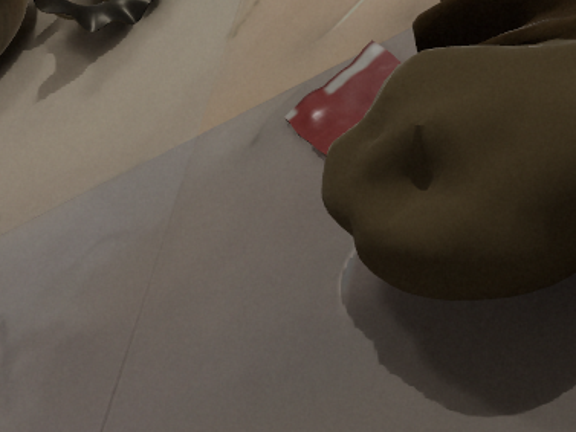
Assess if pixel 561,196 is at a larger distance from the camera than pixel 83,74. Write 1 for yes and 0 for no.
0

Estimate the camera's range to pixel 404,177. Measure in millimetres.
795 mm.

Compare the depth of pixel 430,66 and pixel 95,138. Which is farther?
Pixel 95,138.

Estimate the distance that separates pixel 425,312 and pixel 95,138. Measure in millimetres.
488 mm.

From this vantage point, how far off is pixel 211,405, in millimetres?
867 mm.

